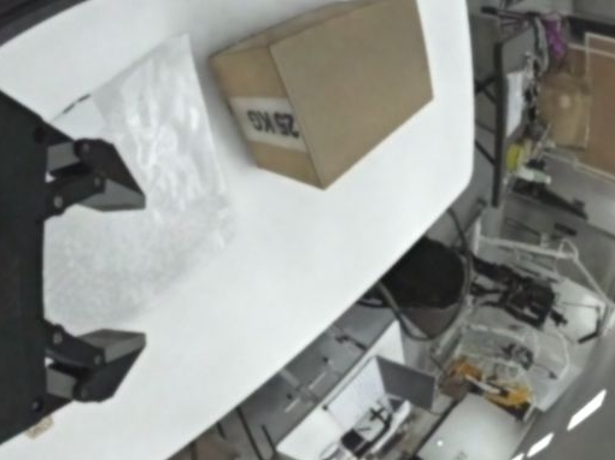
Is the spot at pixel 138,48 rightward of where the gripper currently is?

no

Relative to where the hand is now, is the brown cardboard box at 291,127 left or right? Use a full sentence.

Relative to the end effector, the brown cardboard box at 291,127 falls on the right.

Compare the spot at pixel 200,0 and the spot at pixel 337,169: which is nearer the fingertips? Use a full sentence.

The jaws are nearer to one of the spot at pixel 200,0 and the spot at pixel 337,169, namely the spot at pixel 337,169.

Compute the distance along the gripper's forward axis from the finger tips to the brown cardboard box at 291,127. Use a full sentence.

Along the tool axis, the brown cardboard box at 291,127 sits beyond the tool tip by 10.8 centimetres.

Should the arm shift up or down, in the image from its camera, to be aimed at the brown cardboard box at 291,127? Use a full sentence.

In the camera picture, the jaws need to travel toward the brown cardboard box at 291,127 by going up.

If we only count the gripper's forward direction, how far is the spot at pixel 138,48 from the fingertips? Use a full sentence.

The fingertips would draw level with the spot at pixel 138,48 after a forward move of 7.1 centimetres.

